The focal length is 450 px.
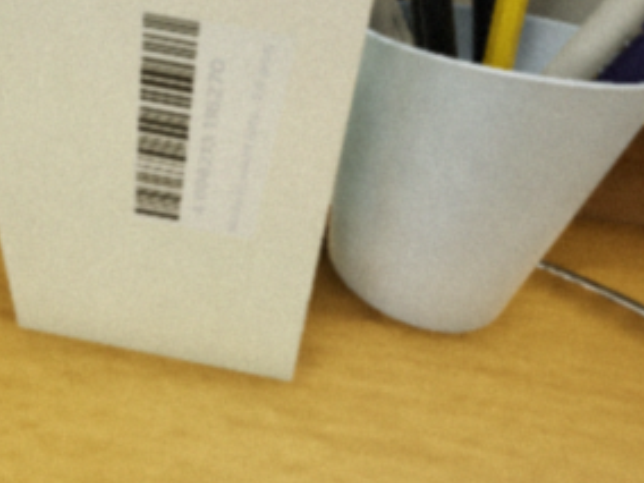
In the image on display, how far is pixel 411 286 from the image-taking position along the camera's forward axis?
5.30 inches

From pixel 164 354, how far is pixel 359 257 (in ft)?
0.20

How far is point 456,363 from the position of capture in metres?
0.14

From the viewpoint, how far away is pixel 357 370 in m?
0.13

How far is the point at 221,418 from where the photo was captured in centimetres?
11.3

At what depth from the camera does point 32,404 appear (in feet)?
0.34

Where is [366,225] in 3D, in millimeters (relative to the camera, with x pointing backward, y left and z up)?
(-130, -9, 7)

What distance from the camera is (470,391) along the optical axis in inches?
5.41

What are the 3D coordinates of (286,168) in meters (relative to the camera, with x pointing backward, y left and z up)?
(-0.082, 0.008, 0.015)

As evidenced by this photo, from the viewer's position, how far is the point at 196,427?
110mm

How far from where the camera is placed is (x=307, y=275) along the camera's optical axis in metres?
0.10
